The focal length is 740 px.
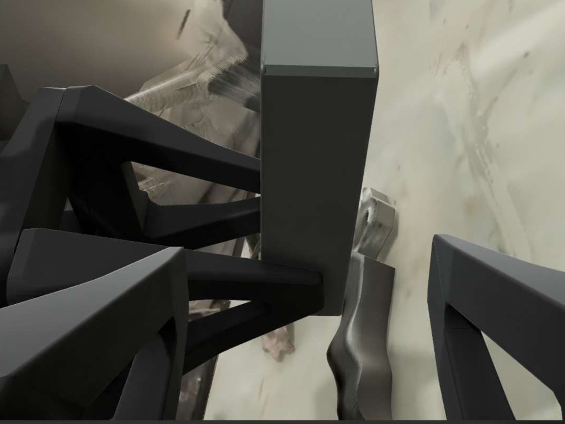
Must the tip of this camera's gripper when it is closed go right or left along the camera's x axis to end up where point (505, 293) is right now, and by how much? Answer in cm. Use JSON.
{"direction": "right", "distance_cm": 2.3}

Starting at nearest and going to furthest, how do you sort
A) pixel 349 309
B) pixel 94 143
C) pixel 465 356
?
pixel 465 356, pixel 94 143, pixel 349 309

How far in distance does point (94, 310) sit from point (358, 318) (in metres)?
0.291

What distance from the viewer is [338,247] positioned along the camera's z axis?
192 millimetres

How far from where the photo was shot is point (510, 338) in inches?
3.51

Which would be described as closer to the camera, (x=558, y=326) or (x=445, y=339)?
(x=558, y=326)

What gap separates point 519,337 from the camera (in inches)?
3.38

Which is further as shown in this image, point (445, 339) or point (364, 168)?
point (364, 168)

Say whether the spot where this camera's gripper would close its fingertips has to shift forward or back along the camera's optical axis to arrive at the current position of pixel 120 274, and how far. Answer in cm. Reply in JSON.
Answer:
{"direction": "back", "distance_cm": 3.1}

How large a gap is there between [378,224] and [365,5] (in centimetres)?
23.7

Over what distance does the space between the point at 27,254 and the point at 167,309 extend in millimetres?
72

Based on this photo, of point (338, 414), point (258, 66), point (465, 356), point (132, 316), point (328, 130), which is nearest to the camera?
point (132, 316)

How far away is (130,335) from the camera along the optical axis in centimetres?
9.6

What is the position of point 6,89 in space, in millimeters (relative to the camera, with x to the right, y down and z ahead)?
(-86, -38, 231)

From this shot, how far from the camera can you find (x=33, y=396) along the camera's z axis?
0.214ft

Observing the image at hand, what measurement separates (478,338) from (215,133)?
60.29 inches

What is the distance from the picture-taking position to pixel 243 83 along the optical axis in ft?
5.084

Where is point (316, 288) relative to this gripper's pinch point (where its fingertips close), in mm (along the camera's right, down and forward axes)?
(5, 9, 63)

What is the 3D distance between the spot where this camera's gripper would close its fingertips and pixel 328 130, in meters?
0.038

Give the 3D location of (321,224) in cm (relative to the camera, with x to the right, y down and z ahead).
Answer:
(1.0, 0.3, 18.5)

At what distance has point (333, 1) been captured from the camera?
16.1 cm

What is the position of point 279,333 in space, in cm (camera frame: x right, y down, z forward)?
(-0.2, 7.8, 47.1)

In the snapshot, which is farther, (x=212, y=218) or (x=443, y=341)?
(x=212, y=218)

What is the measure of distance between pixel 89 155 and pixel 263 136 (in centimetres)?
8.0

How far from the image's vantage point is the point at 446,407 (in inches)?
4.76

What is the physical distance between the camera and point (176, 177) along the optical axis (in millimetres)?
1554

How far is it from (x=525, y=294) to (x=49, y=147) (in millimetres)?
157
